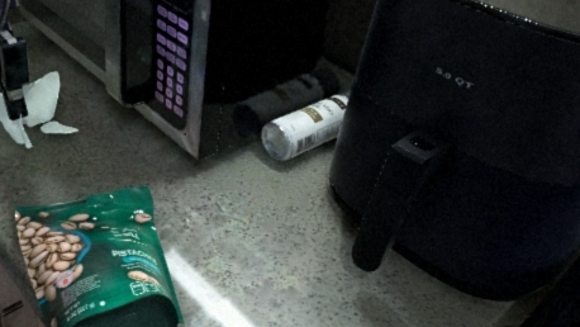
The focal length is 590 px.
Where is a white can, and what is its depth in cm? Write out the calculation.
Location: (317, 117)
Endpoints: (302, 107), (318, 145)
Size in pixels = sqrt((318 - 302)^2 + (145 - 107)^2) = 41 px
True size: about 5.2 cm
Distance = focal length * true size / size in pixels = 590 * 5.2 / 41 = 74.8 cm
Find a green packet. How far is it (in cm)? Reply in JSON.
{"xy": [80, 293], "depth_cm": 49.5}
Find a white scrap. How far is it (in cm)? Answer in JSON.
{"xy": [37, 99], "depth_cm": 74.1}
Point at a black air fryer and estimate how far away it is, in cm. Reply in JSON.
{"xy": [474, 108], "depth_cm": 51.3}
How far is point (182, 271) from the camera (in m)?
0.588
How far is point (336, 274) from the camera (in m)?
0.602
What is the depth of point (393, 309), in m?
0.571
